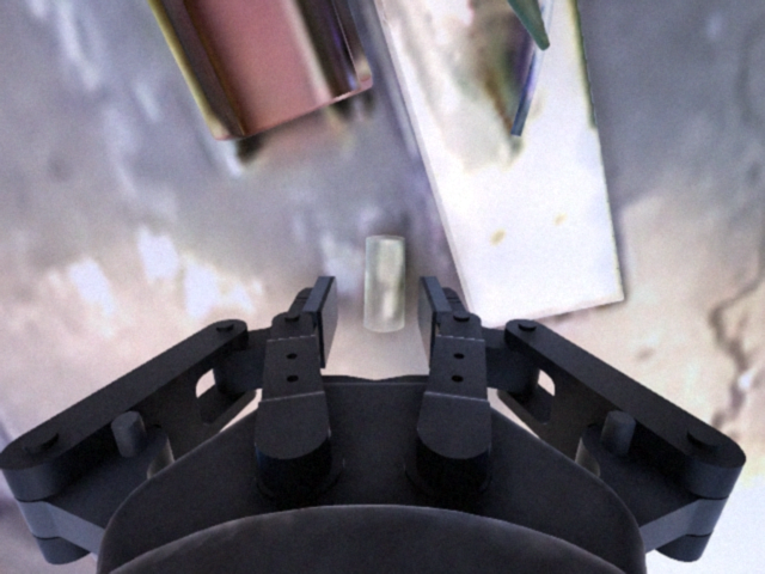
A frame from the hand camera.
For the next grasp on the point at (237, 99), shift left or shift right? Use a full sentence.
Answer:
With the gripper as reference, the point at (237, 99) sits to the left.
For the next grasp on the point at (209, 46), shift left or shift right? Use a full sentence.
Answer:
With the gripper as reference, the point at (209, 46) sits to the left.
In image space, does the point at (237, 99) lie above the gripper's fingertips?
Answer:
Yes.
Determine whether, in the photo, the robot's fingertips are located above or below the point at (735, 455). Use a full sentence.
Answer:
The robot's fingertips appear above the point at (735, 455) in the photo.
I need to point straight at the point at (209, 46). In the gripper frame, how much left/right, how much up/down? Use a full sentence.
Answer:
Move the gripper 5.8 cm to the left and 9.3 cm up.
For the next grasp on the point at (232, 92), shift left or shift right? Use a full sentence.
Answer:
With the gripper as reference, the point at (232, 92) sits to the left.
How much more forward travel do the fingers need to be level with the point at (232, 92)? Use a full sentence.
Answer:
The approach-axis offset between the TCP and the point at (232, 92) is 1.2 cm.
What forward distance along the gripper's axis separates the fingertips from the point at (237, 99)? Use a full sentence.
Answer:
Along the tool axis, the point at (237, 99) sits beyond the tool tip by 1.2 cm.
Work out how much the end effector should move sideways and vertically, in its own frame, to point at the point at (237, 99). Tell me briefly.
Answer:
It's 5.1 cm to the left and 7.6 cm up.
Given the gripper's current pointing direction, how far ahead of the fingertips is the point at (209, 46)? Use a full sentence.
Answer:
The axial distance from the jaws to the point at (209, 46) is 1.2 cm.
